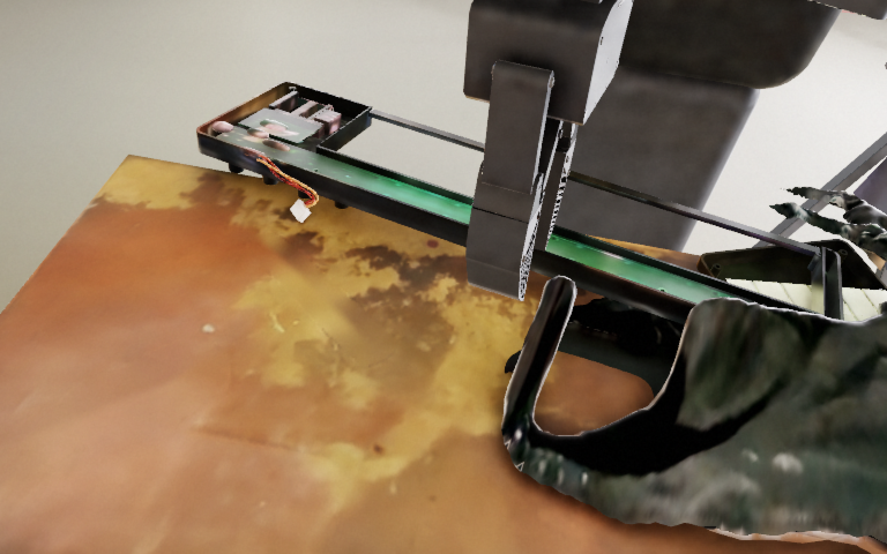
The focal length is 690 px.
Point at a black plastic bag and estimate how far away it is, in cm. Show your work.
Location: (806, 409)
Edge pixels: (690, 523), (708, 299)
Size in the image = sqrt((708 - 690)^2 + (523 - 299)^2) = 225 px
Physical size: about 12.5 cm
Distance = focal length * physical size / size in the image = 690 * 12.5 / 225 = 38.3 cm
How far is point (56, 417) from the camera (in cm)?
38.5
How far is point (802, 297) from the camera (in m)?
0.479
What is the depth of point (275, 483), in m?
0.372
